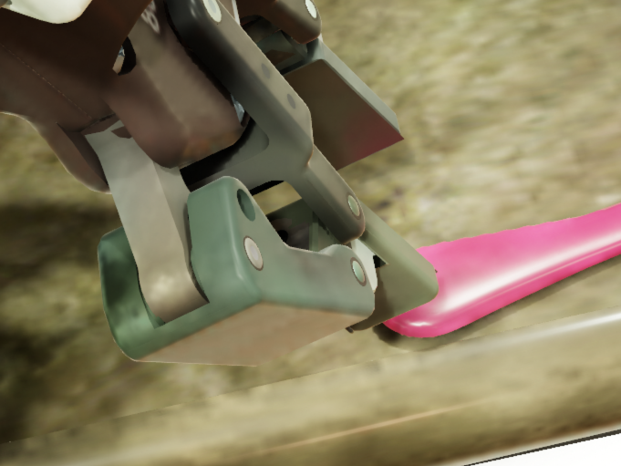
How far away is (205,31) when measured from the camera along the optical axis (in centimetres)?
39.1

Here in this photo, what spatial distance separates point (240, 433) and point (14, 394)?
5.1 centimetres

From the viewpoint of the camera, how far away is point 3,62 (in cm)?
35.8

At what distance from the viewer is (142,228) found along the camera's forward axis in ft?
1.240

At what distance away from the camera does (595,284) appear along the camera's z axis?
515 millimetres

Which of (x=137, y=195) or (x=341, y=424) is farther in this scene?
(x=341, y=424)

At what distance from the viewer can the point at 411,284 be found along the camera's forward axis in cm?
46.2

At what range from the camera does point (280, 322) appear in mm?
392

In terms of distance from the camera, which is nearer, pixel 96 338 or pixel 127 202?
pixel 127 202

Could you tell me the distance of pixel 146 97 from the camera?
0.373m

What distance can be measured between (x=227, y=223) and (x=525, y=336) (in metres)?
0.151

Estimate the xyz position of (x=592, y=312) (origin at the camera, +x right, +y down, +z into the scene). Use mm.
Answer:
(64, 18, 511)

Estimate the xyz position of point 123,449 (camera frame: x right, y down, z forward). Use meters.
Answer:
(-0.041, 0.047, 0.498)

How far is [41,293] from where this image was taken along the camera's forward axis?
519mm

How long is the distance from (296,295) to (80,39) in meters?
0.059

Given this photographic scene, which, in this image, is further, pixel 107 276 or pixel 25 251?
pixel 25 251

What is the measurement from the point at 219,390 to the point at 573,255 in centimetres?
8.5
